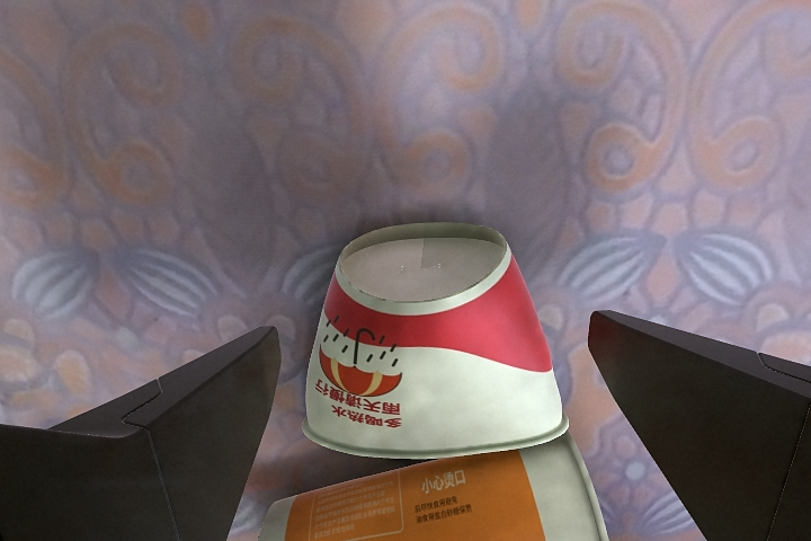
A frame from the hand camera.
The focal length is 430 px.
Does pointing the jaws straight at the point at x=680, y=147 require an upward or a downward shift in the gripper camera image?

Up, as the camera sees it.

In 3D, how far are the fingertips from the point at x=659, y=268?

The gap is 105 mm.

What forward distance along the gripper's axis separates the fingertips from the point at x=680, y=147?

54 mm ahead.

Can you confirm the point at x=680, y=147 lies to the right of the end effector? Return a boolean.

True

